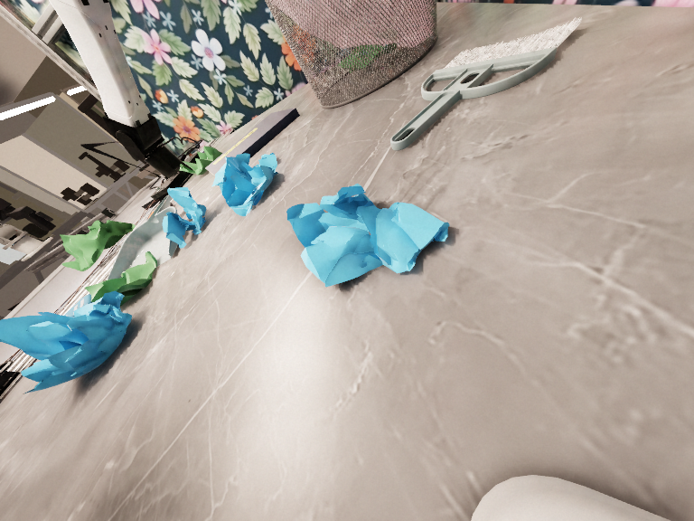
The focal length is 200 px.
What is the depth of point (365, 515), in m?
0.07
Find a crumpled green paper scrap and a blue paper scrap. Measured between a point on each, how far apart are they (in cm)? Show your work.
Crumpled green paper scrap: at (210, 156), depth ≈ 50.0 cm
Blue paper scrap: at (105, 324), depth ≈ 19.0 cm
Difference across the image ≈ 33.7 cm
Depth difference = 50.0 - 19.0 = 31.0 cm
Total distance = √(difference across the image² + depth difference²) = √(33.7² + 31.0²) = 45.8 cm
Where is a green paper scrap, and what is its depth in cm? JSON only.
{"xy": [108, 237], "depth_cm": 41.0}
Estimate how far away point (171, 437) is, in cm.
11.4
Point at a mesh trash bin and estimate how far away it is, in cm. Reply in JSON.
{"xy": [353, 97], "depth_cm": 31.6}
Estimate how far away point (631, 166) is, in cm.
9.0
